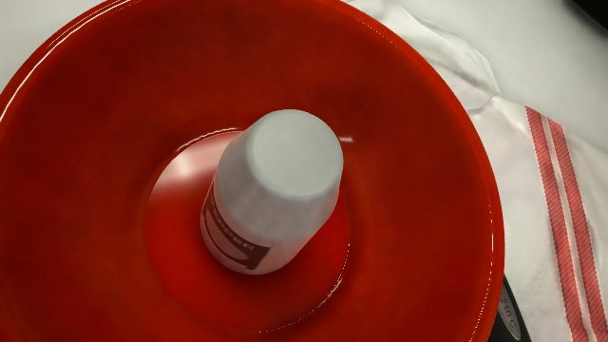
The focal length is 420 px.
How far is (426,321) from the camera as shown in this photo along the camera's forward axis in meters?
0.145

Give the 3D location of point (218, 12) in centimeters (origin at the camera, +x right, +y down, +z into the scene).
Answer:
(-3.3, -6.0, 16.1)

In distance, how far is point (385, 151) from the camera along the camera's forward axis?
7.29 inches

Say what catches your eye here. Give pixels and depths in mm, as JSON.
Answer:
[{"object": "light grey container", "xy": [279, 213], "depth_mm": 115}]

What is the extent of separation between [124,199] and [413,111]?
0.119 m

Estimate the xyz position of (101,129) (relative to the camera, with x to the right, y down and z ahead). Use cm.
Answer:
(-7.3, -1.5, 15.2)

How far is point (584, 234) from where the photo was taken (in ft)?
0.759

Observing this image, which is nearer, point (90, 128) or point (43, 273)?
point (43, 273)

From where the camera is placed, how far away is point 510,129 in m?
0.246

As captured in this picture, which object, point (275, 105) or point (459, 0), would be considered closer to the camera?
point (275, 105)

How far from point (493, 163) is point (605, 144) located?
0.337 ft

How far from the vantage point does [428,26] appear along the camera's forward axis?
0.260 m

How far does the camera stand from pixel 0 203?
4.36 inches

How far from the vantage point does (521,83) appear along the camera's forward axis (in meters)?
0.276

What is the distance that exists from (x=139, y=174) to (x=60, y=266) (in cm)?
5.0

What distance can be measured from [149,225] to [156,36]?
0.235 feet

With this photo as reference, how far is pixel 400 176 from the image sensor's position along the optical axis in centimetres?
18.1

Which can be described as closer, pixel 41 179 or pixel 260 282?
pixel 41 179
